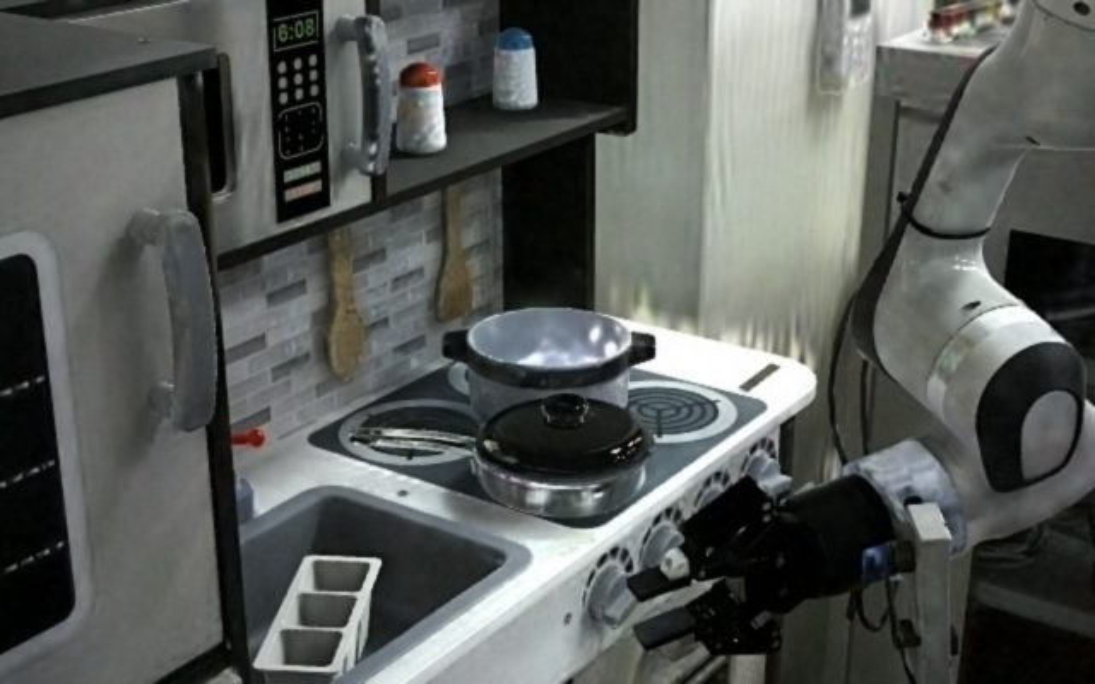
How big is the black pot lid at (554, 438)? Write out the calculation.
Actual span ≈ 12.2 cm
Edge pixels: (475, 438), (655, 438)
Span in the image = 655 - 475 = 180 px
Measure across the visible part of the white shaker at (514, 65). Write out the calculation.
Actual span ≈ 6.2 cm
Edge pixels: (514, 27), (514, 109)
Span in the image = 109 - 27 = 82 px
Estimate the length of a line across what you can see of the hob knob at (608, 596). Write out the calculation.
Actual span ≈ 3.2 cm
Edge pixels: (592, 588), (634, 609)
Span in the image = sqrt((634 - 592)^2 + (609 - 588)^2) = 47 px
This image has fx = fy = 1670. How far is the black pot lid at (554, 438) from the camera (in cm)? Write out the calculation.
Distance = focal length * actual span / span in the image = 1670 * 12.2 / 180 = 113.2 cm
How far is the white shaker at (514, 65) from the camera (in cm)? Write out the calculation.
Distance = focal length * actual span / span in the image = 1670 * 6.2 / 82 = 126.3 cm
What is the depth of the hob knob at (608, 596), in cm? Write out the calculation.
Distance = focal length * actual span / span in the image = 1670 * 3.2 / 47 = 113.7 cm
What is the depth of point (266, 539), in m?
1.089
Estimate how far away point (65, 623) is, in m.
0.717
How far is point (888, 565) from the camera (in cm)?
106.1
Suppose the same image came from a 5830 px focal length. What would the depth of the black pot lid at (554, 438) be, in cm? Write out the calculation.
Distance = focal length * actual span / span in the image = 5830 * 12.2 / 180 = 395.1 cm
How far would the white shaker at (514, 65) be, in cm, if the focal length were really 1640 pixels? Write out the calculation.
Distance = focal length * actual span / span in the image = 1640 * 6.2 / 82 = 124.0 cm
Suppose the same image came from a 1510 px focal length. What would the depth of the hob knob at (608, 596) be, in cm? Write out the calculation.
Distance = focal length * actual span / span in the image = 1510 * 3.2 / 47 = 102.8 cm
